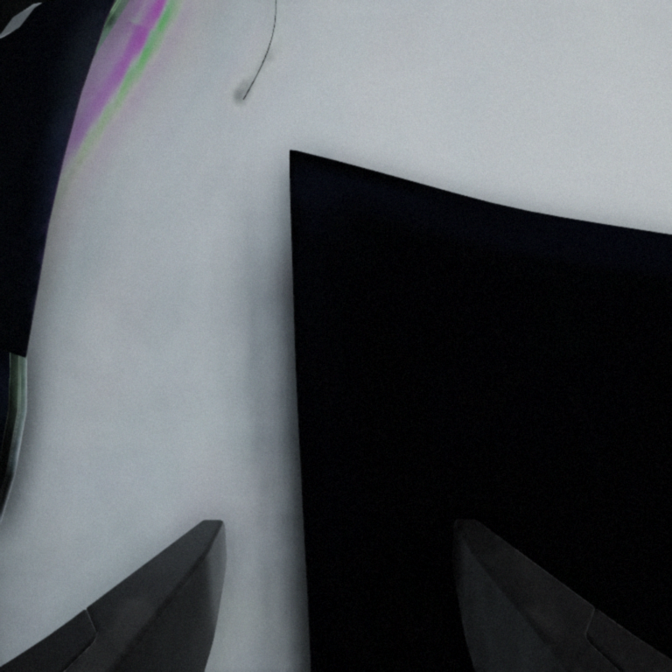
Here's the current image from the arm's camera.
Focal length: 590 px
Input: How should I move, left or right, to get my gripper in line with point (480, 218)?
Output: Right
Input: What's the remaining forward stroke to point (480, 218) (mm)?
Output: 49 millimetres
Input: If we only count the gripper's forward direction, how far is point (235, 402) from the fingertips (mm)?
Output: 33 millimetres
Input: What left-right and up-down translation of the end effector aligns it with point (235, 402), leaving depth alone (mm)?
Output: 25 millimetres left and 17 millimetres up
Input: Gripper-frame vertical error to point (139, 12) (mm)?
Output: 114 millimetres up
